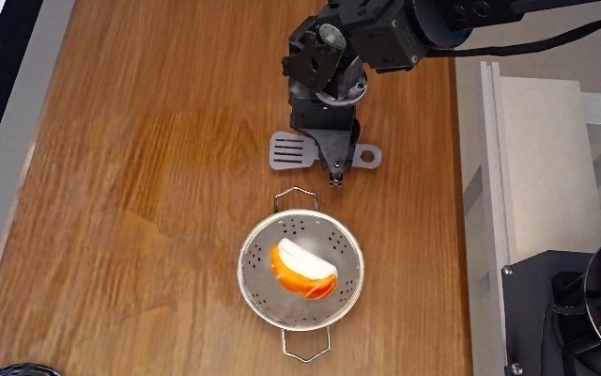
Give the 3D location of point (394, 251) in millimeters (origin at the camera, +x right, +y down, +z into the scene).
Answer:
(79, 53, 488)

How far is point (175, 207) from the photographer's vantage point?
506 millimetres

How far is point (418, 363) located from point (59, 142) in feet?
1.212

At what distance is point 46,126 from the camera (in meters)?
0.541

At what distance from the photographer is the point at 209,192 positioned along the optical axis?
20.16 inches

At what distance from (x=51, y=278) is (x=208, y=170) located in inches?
6.25

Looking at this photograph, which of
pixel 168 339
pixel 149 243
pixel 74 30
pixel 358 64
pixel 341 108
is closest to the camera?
pixel 358 64

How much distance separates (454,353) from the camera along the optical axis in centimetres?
45.2

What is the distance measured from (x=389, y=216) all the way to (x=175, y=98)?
0.232 meters

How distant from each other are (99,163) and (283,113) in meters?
0.174

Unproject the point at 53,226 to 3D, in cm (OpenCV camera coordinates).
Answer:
(-21.2, 3.3, 49.8)

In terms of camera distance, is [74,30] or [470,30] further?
[74,30]

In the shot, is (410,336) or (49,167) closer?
(410,336)

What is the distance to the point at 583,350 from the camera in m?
0.423

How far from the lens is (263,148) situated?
531 mm

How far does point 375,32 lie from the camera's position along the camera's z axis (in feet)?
0.963

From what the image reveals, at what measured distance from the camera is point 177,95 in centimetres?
55.7
